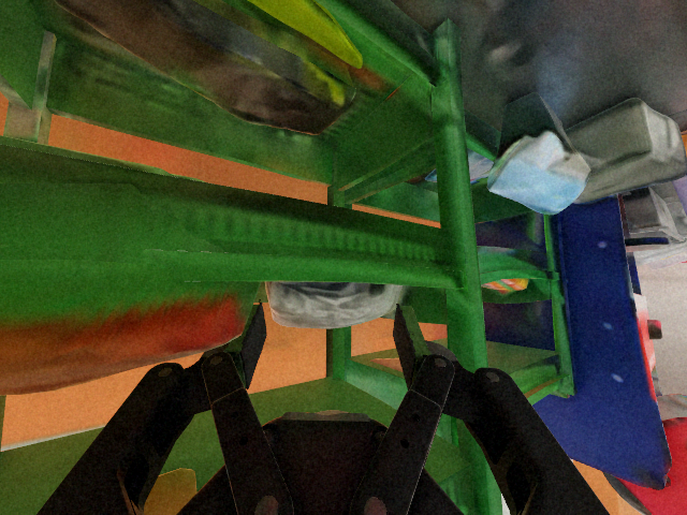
Figure out whether the spot at <160, 226> or the spot at <248, 20> is nearer the camera. -> spot at <160, 226>
From the camera, how far is the brown packet at <290, 88>? Use inches. -> 8.0
Work out how far the spot at <626, 70> is from the camera's viewpoint. Use inches. -> 9.9
